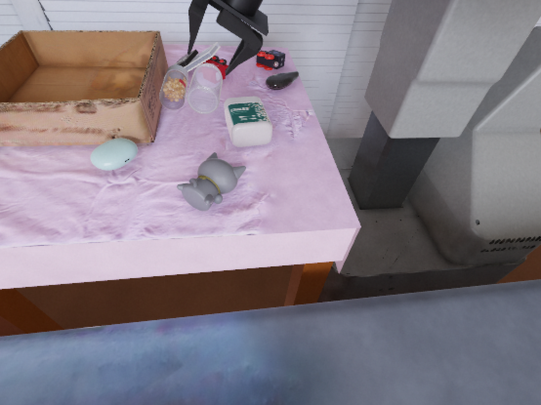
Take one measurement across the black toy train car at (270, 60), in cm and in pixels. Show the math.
True span ≈ 6.3 cm
Opposite edges: (256, 60), (285, 60)
Span in the image = 285 - 256 = 29 px
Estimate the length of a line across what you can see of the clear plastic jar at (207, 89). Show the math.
True span ≈ 5.0 cm
Opposite edges: (189, 86), (220, 91)
Span in the image = √((220 - 189)² + (91 - 86)²) = 31 px
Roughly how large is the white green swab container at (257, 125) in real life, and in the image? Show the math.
True span ≈ 7.2 cm
Opposite edges: (246, 102), (251, 146)
Span in the image = √((251 - 246)² + (146 - 102)²) = 44 px
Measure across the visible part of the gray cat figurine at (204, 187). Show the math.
True span ≈ 7.1 cm
Opposite edges: (188, 203), (230, 164)
Span in the image = √((230 - 188)² + (203 - 164)²) = 57 px
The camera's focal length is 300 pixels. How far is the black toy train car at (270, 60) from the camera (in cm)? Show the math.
Distance = focal length · true span / span in the image = 300 · 6.3 / 29 = 65.2 cm
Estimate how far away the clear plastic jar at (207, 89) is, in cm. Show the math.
Distance = focal length · true span / span in the image = 300 · 5.0 / 31 = 48.4 cm
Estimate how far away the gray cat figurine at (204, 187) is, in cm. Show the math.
Distance = focal length · true span / span in the image = 300 · 7.1 / 57 = 37.4 cm
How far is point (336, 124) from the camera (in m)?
1.20
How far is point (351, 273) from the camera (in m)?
0.66
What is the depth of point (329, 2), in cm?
85.6
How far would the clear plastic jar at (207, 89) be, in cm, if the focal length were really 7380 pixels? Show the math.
Distance = focal length · true span / span in the image = 7380 · 5.0 / 31 = 1190.3 cm
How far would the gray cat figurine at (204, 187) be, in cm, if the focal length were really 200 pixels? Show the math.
Distance = focal length · true span / span in the image = 200 · 7.1 / 57 = 24.9 cm
